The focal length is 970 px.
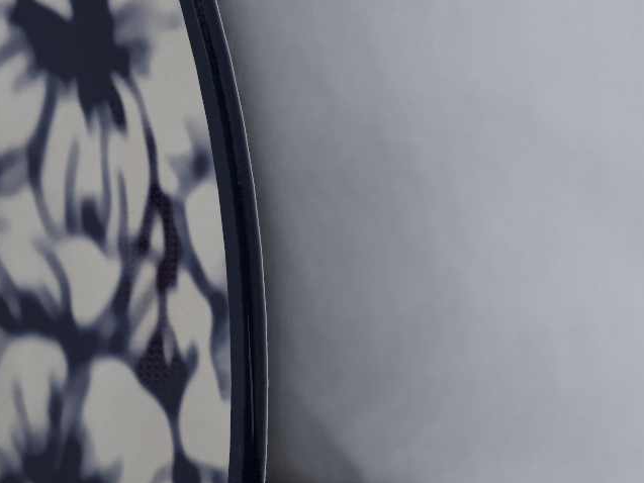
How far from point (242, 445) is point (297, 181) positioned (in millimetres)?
32

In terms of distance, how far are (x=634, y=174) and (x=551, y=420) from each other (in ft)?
0.082

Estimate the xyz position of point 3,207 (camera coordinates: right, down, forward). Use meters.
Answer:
(-0.027, -0.003, 0.083)

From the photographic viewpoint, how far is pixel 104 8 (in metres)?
0.075

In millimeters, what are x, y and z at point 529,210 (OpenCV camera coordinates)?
(20, -3, 94)

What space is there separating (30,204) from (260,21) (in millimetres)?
29

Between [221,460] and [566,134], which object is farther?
[566,134]

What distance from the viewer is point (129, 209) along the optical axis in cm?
7.6

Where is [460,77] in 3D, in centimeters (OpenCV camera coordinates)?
(1.4, -1.6, 9.4)

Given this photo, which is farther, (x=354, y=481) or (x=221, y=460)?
(x=354, y=481)

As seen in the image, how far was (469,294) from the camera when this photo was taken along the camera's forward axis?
0.094m

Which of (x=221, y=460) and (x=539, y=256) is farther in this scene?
(x=539, y=256)

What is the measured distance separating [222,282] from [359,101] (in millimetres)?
31

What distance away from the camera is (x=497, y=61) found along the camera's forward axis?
94mm

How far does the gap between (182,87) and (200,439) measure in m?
0.026

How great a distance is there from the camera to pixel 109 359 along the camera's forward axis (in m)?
0.078

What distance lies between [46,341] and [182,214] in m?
0.019

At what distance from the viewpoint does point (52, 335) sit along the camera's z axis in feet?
0.267

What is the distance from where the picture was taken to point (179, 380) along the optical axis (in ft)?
0.241

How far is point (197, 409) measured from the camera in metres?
0.072

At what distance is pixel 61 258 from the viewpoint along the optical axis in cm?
8.1
